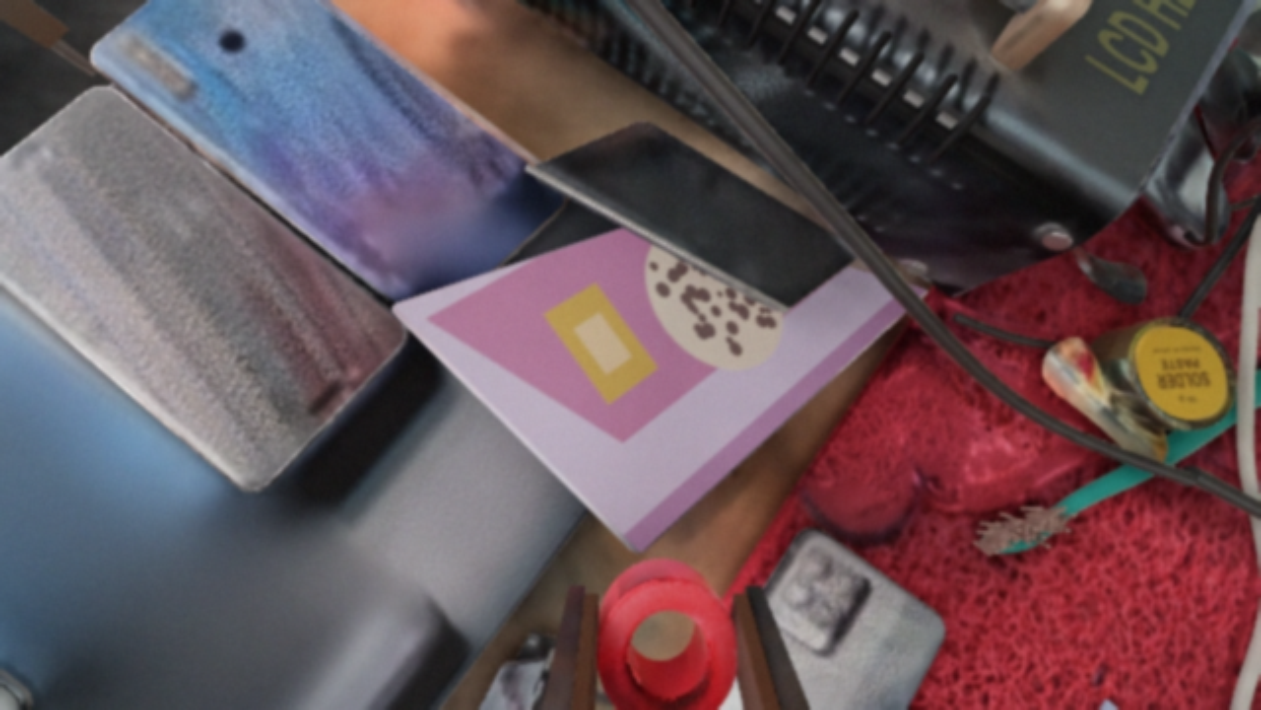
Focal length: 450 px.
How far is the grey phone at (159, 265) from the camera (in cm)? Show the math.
Actual span: about 16.7 cm
Edges: (18, 144), (336, 417)
Span in pixels = sqrt((336 - 18)^2 + (417 - 144)^2) = 419 px
Depth = focal length * actual span / span in pixels = 450 * 16.7 / 419 = 17.9 cm
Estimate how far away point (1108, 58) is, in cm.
15.2
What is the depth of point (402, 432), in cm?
17.1
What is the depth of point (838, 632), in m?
0.186
